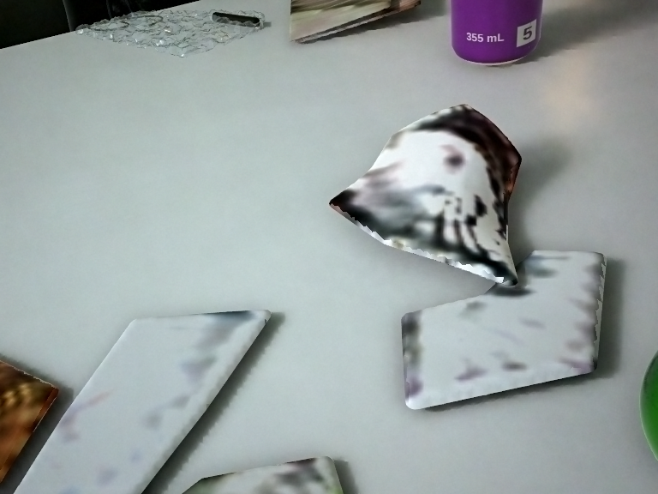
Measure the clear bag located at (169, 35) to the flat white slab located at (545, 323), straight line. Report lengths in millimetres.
A string stretched from the clear bag located at (169, 35) to the flat white slab located at (545, 323) would measure 482 millimetres.

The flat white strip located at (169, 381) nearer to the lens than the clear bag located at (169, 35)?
Yes.

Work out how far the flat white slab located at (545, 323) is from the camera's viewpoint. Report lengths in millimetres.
The distance between the lens and the flat white slab located at (545, 323) is 242 millimetres.

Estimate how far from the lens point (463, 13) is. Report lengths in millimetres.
Point (463, 13) sits 419 millimetres from the camera.

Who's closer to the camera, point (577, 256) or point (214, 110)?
Point (577, 256) and point (214, 110) differ in depth, and the closer of them is point (577, 256).

